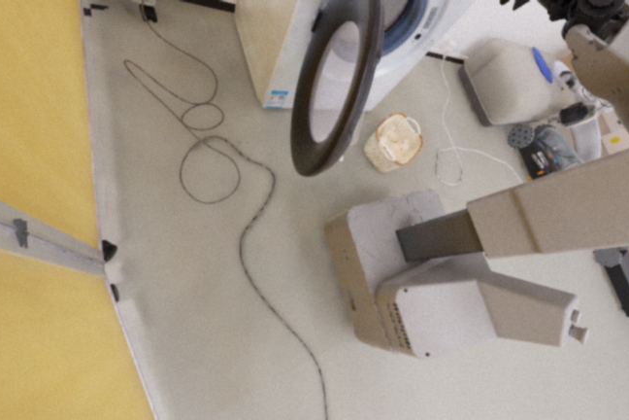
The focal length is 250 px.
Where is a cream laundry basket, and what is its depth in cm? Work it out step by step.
Location: (415, 151)
Endpoints: (373, 164), (416, 121)
Span in pixels = √((416 - 373)² + (164 - 121)²) = 61 px
Actual span ≈ 32.3 cm
Depth = focal length × actual span / span in pixels = 250 × 32.3 / 61 = 132.4 cm
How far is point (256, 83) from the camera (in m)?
1.025
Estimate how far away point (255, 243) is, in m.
0.904
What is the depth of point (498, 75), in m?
1.750
